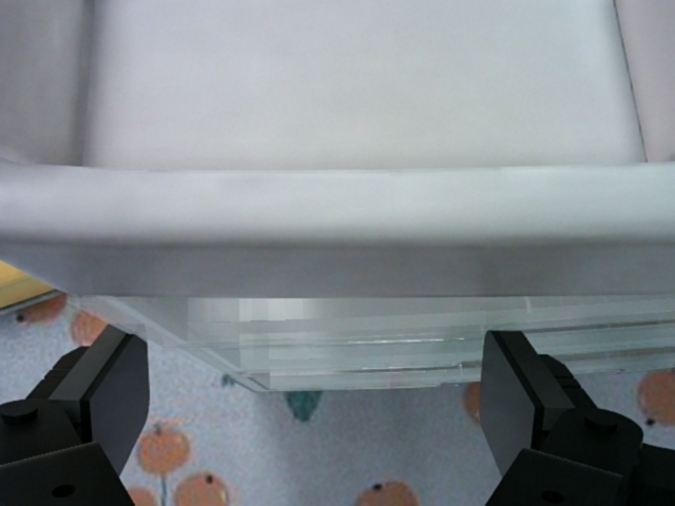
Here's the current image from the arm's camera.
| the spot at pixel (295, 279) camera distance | 9.5 cm. |
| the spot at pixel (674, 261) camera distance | 8.7 cm. |
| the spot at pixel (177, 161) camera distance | 10.2 cm. |
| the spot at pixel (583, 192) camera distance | 7.8 cm. |
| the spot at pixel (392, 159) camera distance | 10.1 cm. |
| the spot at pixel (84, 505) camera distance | 7.7 cm. |
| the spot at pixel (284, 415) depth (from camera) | 28.5 cm. |
